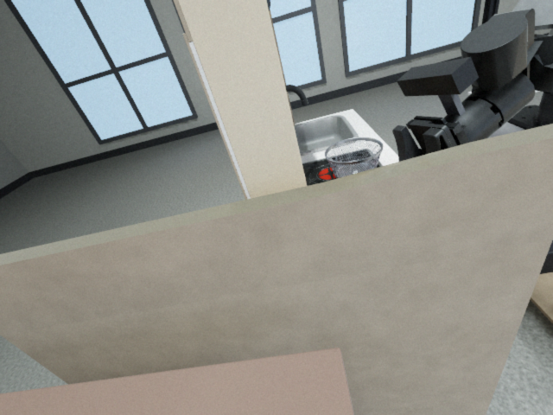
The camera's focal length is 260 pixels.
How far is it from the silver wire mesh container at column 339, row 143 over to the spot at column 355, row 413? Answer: 22.8 inches
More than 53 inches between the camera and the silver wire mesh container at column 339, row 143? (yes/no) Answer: No
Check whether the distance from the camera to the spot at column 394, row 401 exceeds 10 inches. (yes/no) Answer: Yes
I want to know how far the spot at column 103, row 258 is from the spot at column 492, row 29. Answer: 20.5 inches
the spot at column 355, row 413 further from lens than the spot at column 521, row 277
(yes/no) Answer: Yes
